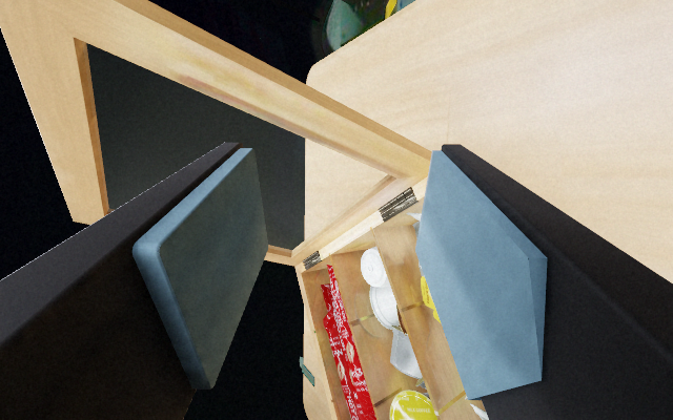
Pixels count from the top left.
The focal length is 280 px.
Query: From where this photo was taken, how far away is the red coffee sachet at pixel 335,348?
A) 0.308 meters
B) 0.150 meters
C) 0.630 meters
D) 1.291 meters
Result: A) 0.308 meters
Query: Out of the spot at 253,108 and the spot at 408,33, which one is the farther away?
A) the spot at 408,33
B) the spot at 253,108
Result: A) the spot at 408,33
Query: What's the range from the camera to the spot at 150,410?
A) 0.017 meters
B) 0.035 meters
C) 0.008 meters
D) 0.070 meters
Result: B) 0.035 meters
Query: Does the spot at 360,390 appear deeper in the image than the spot at 258,268?
A) No
B) Yes
Result: B) Yes
Query: how far away is the spot at 483,148 from the camera in this shot
A) 0.957 meters
B) 0.479 meters
C) 0.120 meters
D) 0.239 meters
Result: D) 0.239 meters
Query: the depth at the spot at 483,22?
A) 0.236 meters
B) 0.459 meters
C) 0.063 meters
D) 0.122 meters
Result: A) 0.236 meters
